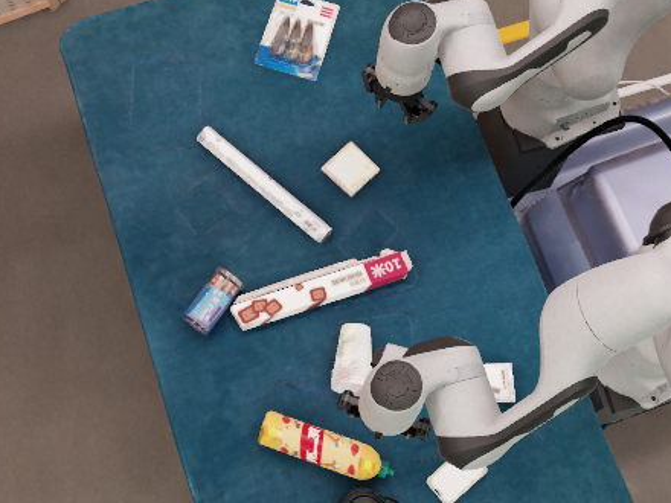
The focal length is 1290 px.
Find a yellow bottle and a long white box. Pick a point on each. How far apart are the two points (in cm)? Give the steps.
Yellow bottle: at (302, 438), depth ≈ 219.9 cm
Long white box: at (253, 311), depth ≈ 229.8 cm
Difference in the image plane ≈ 21.9 cm
Depth difference = 229.8 - 219.9 = 9.9 cm
Straight-line distance = sqrt(difference in the image plane^2 + depth difference^2) = sqrt(21.9^2 + 9.9^2) = 24.0 cm
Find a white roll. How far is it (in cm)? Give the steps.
Position in the image: (214, 140)
Edge pixels: (201, 132), (327, 237)
Span in pixels = sqrt((327 - 201)^2 + (237 - 132)^2) = 164 px
True span ≈ 31.1 cm
Distance = focal length * true span / span in pixels = 1290 * 31.1 / 164 = 244.6 cm
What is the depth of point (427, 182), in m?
2.42
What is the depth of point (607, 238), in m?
2.40
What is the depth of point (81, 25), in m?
2.56
